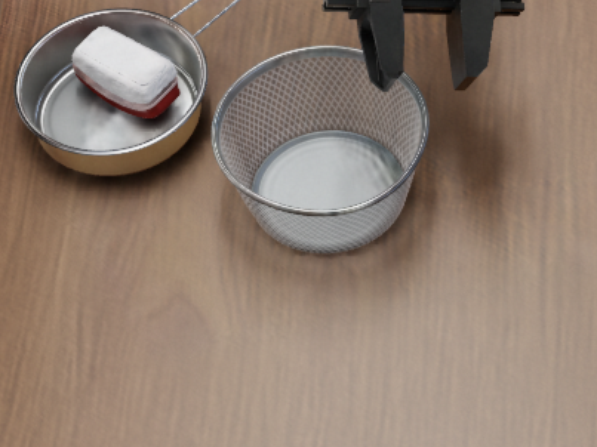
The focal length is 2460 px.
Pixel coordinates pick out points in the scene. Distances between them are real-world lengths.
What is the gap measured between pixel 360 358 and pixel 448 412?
54mm

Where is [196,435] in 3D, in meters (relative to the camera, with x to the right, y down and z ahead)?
(-0.050, 0.104, 1.204)

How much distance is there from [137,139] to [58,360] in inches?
5.72

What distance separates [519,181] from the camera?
1.285m

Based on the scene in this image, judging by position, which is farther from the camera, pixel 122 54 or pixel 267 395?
pixel 122 54

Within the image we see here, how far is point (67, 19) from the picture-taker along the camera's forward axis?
138.3 centimetres

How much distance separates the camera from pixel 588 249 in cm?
125.4

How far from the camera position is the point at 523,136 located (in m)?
1.303

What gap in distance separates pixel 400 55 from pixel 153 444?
0.226 meters

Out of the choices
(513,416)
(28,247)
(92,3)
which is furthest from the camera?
(92,3)

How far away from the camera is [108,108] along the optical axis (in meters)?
1.337

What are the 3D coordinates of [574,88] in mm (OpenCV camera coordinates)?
(148, -73, 1321)

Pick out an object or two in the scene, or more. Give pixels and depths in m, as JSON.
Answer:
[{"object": "metal pan", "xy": [104, 130], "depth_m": 1.328}, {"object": "silver mesh basket", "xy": [322, 130], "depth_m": 1.311}]

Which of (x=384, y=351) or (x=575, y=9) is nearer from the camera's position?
(x=384, y=351)

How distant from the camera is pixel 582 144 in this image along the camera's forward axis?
4.253 ft

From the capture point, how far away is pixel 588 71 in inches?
52.25

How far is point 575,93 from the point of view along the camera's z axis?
1318 millimetres

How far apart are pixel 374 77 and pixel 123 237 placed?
0.547 ft
